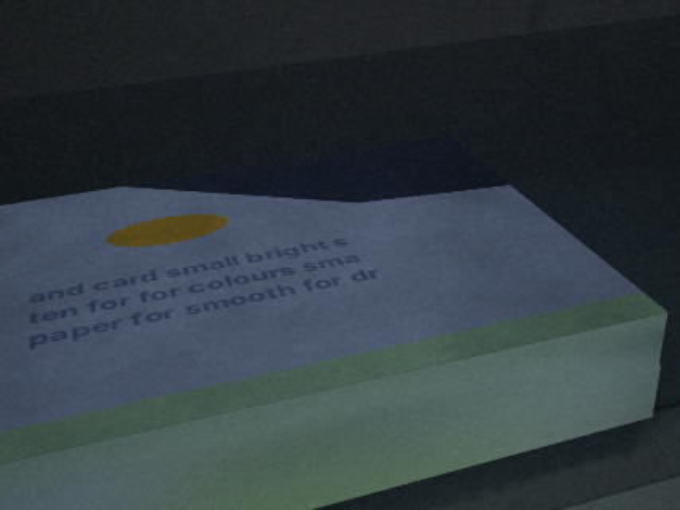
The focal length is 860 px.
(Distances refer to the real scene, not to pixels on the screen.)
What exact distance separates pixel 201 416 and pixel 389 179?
0.133m

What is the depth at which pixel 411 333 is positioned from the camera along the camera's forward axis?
212mm

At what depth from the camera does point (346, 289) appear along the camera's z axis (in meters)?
0.232

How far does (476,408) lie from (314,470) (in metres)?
0.042

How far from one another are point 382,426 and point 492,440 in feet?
0.108

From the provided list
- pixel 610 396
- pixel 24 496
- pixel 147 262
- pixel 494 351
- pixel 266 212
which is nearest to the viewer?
pixel 24 496

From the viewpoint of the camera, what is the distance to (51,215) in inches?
11.04

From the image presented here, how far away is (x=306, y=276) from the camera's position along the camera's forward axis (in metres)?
0.239

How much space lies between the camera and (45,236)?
10.52 inches

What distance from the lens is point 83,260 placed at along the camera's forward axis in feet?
0.828

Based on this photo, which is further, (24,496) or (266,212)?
(266,212)

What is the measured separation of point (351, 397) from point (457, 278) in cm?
5.5

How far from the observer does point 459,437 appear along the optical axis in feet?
0.702

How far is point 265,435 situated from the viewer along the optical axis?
0.194m

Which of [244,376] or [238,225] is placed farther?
[238,225]

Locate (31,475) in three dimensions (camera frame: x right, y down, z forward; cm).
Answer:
(-6.5, 4.6, 18.0)

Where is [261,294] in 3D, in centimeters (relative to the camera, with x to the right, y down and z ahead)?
(-2.1, 1.1, 23.1)

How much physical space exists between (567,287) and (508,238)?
0.031m

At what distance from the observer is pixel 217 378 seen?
0.652 ft

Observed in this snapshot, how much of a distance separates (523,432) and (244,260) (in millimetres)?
91

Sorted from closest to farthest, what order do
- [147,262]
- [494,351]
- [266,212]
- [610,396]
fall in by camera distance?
[494,351], [610,396], [147,262], [266,212]

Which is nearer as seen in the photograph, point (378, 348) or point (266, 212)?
point (378, 348)

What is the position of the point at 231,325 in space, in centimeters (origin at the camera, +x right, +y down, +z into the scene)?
(-2.8, 1.8, 21.8)
